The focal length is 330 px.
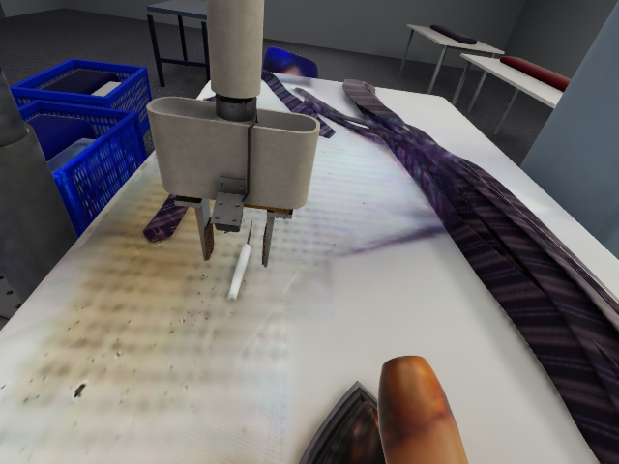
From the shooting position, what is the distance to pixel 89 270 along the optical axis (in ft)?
1.342

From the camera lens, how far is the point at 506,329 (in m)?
0.424

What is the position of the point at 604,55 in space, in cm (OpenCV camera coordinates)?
(61.2, -36.7, 67.9)

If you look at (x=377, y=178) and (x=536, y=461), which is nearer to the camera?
(x=536, y=461)

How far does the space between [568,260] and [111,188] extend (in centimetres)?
199.4

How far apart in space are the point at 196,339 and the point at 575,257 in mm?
485

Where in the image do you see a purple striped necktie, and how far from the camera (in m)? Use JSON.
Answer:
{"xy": [153, 230], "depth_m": 0.475}

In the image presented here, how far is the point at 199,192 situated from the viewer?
324 millimetres

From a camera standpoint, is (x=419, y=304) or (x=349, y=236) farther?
(x=349, y=236)

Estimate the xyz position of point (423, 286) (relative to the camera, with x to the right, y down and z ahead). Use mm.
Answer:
(161, 78, 465)

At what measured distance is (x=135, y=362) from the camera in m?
0.327

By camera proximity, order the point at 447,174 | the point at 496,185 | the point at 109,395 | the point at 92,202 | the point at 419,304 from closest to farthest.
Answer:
the point at 109,395 → the point at 419,304 → the point at 496,185 → the point at 447,174 → the point at 92,202

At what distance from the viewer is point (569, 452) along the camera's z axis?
0.315 m

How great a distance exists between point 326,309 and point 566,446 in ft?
0.889

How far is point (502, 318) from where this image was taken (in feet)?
1.436

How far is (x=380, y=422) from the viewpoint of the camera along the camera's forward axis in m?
0.198

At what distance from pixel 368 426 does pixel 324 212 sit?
363 mm

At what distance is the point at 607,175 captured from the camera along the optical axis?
25.44 inches
